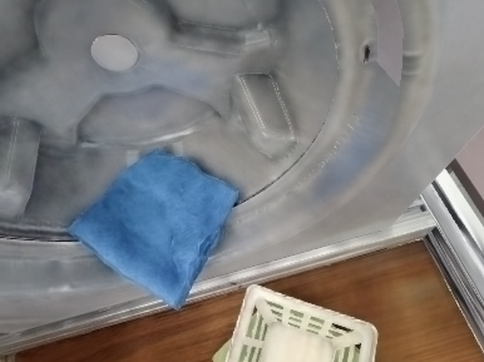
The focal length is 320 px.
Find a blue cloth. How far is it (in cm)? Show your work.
Position in the image: (166, 206)
Opposite edges: (120, 274), (191, 161)
Span in pixels = √((191 - 120)² + (274 - 161)²) = 133 px
True span ≈ 10.2 cm
Depth = focal length · true span / span in pixels = 320 · 10.2 / 133 = 24.5 cm
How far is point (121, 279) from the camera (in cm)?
24.9
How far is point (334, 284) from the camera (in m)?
0.320
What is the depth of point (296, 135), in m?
0.215
